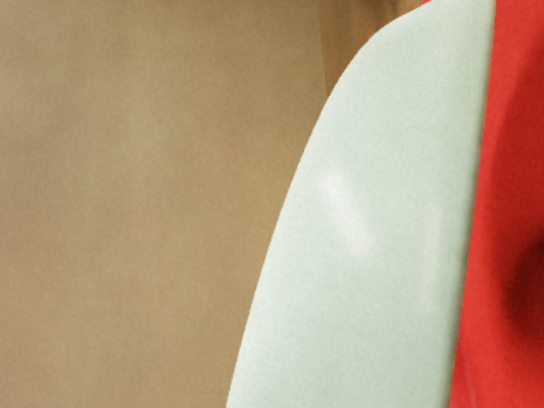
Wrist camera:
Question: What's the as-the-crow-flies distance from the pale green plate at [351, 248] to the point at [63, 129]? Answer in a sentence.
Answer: The real-world distance between the pale green plate at [351, 248] and the point at [63, 129] is approximately 56.1 centimeters.

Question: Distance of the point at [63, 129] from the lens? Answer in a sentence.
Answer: Looking through the camera, the point at [63, 129] is about 52.9 centimeters away.

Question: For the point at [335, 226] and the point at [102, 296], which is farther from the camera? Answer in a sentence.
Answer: Depth comparison of the point at [335, 226] and the point at [102, 296]: the farther is the point at [102, 296].

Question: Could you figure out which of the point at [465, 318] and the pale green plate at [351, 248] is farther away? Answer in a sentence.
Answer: Seen from the camera, of the point at [465, 318] and the pale green plate at [351, 248] the further one is the point at [465, 318].

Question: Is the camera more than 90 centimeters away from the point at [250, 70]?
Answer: No

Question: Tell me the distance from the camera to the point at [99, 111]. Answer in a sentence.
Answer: The point at [99, 111] is at a depth of 54.0 centimeters.

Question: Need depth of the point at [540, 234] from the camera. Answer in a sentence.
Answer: From where the picture was taken, the point at [540, 234] is about 15.8 centimeters away.

